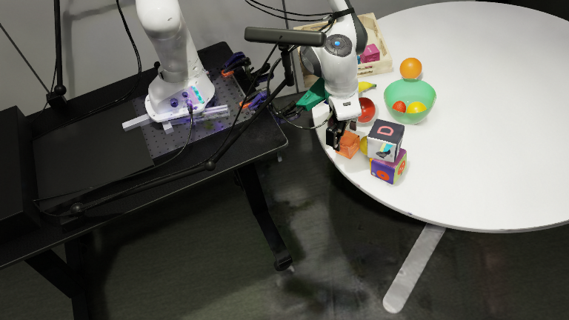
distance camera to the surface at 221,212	2.2 m.
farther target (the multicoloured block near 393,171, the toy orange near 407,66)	The toy orange.
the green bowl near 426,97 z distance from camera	1.5 m.
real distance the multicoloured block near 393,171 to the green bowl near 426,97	0.3 m.
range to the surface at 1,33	2.1 m.
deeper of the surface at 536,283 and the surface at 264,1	The surface at 264,1.
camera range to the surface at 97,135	1.5 m.
